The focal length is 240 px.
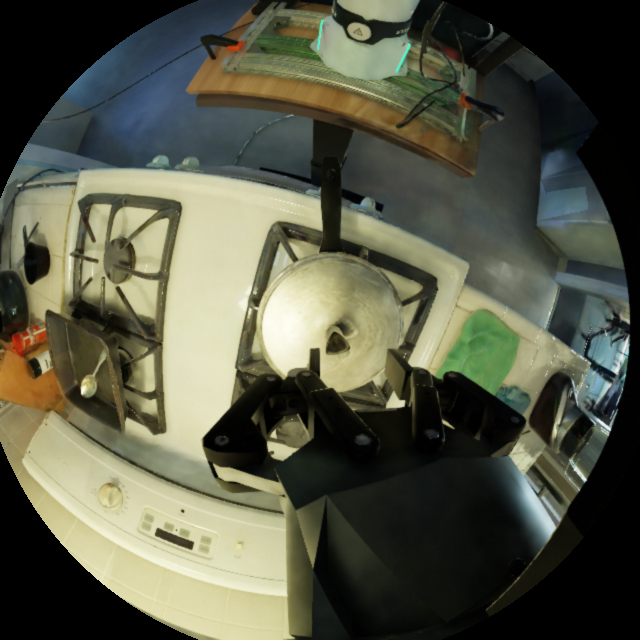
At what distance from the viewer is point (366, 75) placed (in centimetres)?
24.1

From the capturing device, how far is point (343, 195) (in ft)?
3.280

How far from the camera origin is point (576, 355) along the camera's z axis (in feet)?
1.308

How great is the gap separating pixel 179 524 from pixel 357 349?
0.431 meters

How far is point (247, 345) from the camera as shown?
1.115 ft

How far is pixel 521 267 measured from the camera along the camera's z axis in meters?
1.249

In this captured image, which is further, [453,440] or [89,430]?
[89,430]

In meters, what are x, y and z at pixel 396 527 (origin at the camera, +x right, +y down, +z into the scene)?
(0.014, 0.037, 0.029)

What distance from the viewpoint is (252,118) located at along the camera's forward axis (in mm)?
948

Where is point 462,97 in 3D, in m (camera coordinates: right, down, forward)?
(0.273, -0.427, 0.245)

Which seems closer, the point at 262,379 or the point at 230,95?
the point at 262,379

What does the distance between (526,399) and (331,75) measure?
0.815m

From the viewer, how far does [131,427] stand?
1.263ft

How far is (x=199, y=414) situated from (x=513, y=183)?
2104 millimetres

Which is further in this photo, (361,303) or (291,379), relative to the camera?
(361,303)

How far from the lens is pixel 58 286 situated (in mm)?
282

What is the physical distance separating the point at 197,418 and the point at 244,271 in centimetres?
29.9
